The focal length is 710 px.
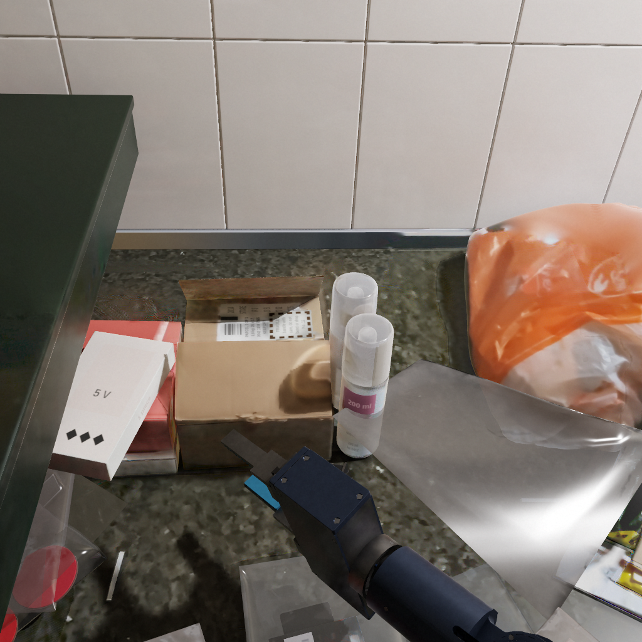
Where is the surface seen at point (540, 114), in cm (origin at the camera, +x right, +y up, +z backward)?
(31.6, 29.8, -101.8)

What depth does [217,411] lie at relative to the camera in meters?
0.766

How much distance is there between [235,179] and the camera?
106.4 cm

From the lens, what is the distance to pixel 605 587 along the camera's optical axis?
2.369 feet

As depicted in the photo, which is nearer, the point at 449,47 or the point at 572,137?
the point at 449,47

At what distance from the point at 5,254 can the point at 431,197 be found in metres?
0.646

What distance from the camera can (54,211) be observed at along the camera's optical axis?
747 mm

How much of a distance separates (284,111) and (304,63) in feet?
0.243

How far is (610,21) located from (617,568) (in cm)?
68.7

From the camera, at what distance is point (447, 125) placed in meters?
1.023

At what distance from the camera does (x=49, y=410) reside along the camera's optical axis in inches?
24.35

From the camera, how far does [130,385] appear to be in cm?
75.9

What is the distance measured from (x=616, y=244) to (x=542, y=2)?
328 millimetres

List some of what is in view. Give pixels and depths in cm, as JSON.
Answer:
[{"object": "white bottle", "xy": [368, 400], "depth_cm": 77.0}, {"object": "white box", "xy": [124, 449], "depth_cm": 72.1}, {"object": "large empty clear plastic bag", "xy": [531, 474], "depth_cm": 76.8}]

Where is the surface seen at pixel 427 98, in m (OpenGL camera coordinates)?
(0.150, 0.313, -0.993)

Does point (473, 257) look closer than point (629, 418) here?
No

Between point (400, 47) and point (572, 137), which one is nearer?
point (400, 47)

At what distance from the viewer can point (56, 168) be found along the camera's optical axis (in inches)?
31.96
